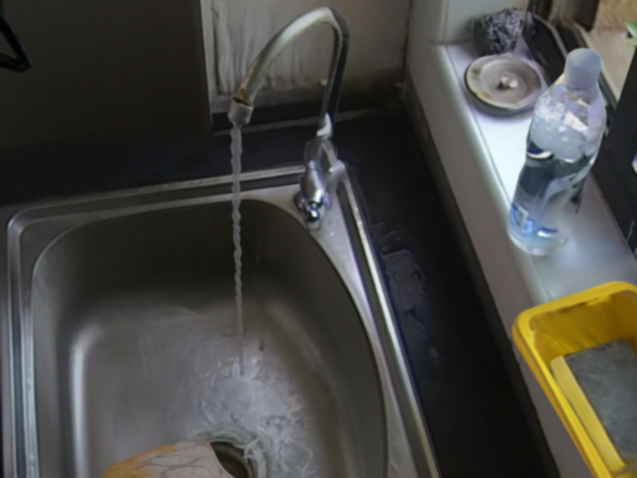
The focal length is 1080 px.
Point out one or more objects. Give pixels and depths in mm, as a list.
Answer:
- small round dish (486,81): 1188 mm
- clear water bottle (529,223): 1014 mm
- silver tap (314,212): 1211 mm
- tap spout (265,57): 987 mm

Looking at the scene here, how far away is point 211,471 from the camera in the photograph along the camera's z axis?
124.2cm

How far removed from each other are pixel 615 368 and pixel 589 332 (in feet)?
0.139

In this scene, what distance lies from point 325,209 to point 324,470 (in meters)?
0.306

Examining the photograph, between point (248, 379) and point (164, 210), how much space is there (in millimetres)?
242

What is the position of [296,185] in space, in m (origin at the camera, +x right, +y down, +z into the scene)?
(-0.027, -0.064, 1.294)

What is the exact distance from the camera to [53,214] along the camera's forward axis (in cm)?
125.5

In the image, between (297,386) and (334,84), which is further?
(297,386)

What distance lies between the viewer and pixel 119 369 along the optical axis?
1.348 metres

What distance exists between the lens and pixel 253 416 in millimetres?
1316

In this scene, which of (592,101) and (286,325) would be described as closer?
(592,101)

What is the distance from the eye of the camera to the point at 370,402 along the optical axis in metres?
1.164

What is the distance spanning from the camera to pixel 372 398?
1152mm

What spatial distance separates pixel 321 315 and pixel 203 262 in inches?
6.49

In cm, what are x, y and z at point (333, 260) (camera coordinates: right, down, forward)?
(1.8, 2.4, 122.4)

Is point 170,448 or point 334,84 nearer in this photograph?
point 334,84

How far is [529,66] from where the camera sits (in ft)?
3.893

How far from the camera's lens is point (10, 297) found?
1.174 meters
